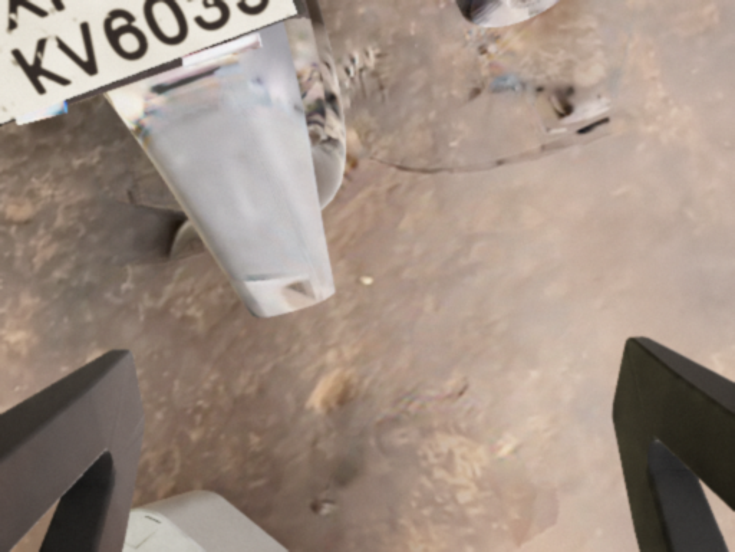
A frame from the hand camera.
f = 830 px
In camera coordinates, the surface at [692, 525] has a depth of 0.100m.
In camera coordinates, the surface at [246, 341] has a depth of 1.105m.
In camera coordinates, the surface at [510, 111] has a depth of 1.105m.
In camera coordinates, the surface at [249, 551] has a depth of 0.894m.
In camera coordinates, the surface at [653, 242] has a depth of 1.053m.
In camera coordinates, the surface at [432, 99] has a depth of 1.122m.
